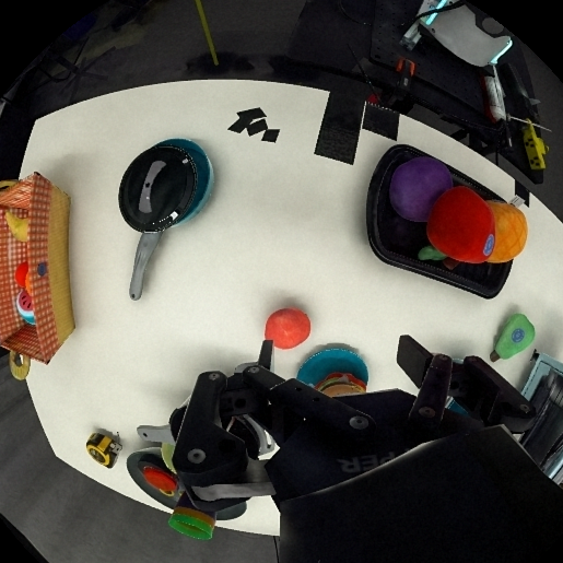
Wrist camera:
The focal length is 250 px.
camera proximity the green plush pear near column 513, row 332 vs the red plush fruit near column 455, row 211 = the red plush fruit
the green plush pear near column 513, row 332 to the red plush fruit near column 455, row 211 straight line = 26 centimeters
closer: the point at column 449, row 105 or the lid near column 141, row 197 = the lid near column 141, row 197
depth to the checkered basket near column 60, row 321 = 27 centimeters
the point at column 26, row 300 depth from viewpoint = 26 centimeters
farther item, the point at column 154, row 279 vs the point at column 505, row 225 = the point at column 154, row 279
